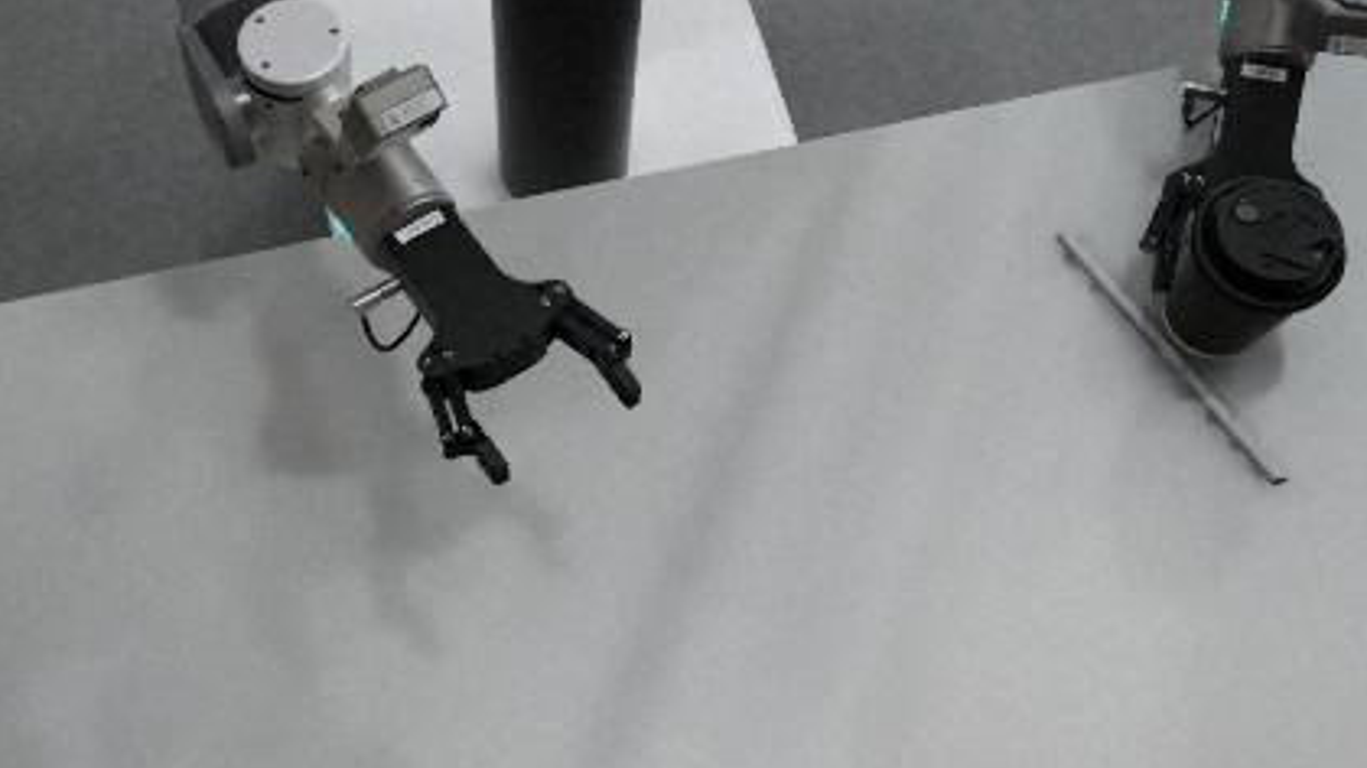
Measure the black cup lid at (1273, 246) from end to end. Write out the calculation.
True size ≈ 8.9 cm
Endpoints: (1191, 226), (1343, 264)
Apparent size = √((1343 - 1191)² + (264 - 226)²) = 157 px
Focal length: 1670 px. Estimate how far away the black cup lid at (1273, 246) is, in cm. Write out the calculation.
Depth = focal length · true size / apparent size = 1670 · 8.9 / 157 = 94.7 cm
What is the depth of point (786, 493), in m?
1.019
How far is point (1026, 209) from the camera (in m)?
1.095
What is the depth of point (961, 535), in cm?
101.0
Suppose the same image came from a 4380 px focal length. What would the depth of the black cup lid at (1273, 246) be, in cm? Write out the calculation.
Depth = focal length · true size / apparent size = 4380 · 8.9 / 157 = 248.3 cm
